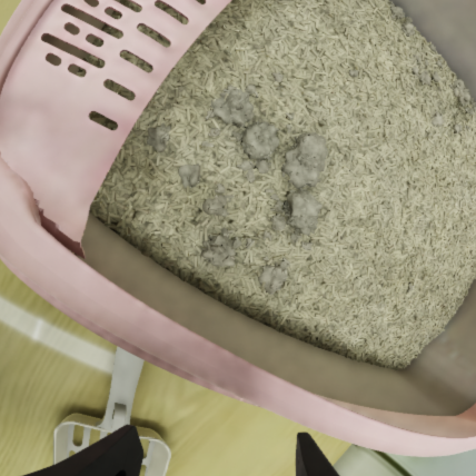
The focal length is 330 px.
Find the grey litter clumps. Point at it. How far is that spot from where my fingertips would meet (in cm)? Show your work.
Where the fingertips would meet: pixel (214, 446), depth ≈ 8.1 cm
Grey litter clumps: pixel (309, 164), depth ≈ 21.4 cm
Forward = object depth − fingertip depth = 21.4 − 8.1 = 13.3 cm
Right of the fingertips ≈ 4.2 cm
Down from the fingertips ≈ -10.3 cm
Distance = √(forward² + right² + down²) = √(13.3² + 4.2² + (-10.3)²) = 17.3 cm
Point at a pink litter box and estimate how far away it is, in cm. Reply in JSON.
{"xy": [444, 394], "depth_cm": 25.6}
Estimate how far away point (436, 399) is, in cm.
24.9
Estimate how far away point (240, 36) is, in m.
0.200
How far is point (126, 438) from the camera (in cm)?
7.3
